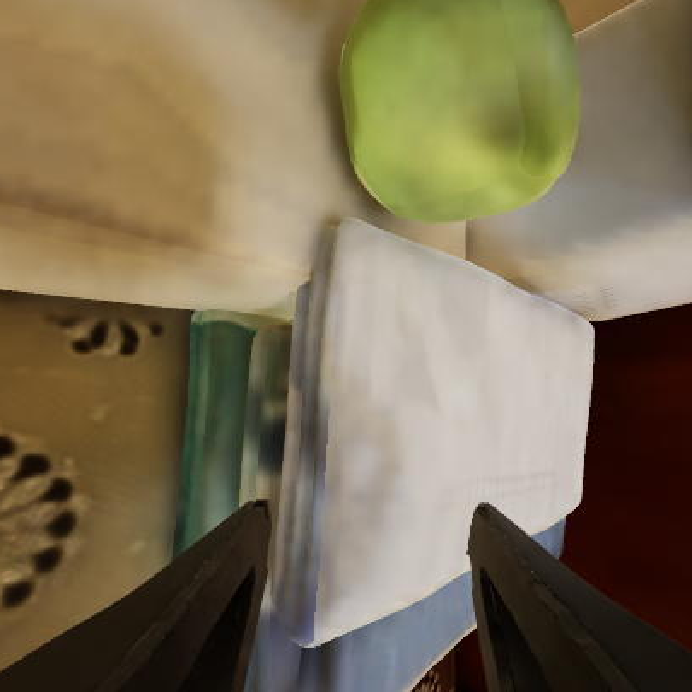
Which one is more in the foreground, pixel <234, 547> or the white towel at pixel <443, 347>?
pixel <234, 547>

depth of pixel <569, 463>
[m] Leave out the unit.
0.208

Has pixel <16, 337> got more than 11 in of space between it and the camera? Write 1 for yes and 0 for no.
0

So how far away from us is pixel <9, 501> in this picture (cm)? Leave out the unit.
12.4

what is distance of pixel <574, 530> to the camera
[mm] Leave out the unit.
313

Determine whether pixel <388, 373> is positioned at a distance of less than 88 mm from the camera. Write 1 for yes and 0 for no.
0

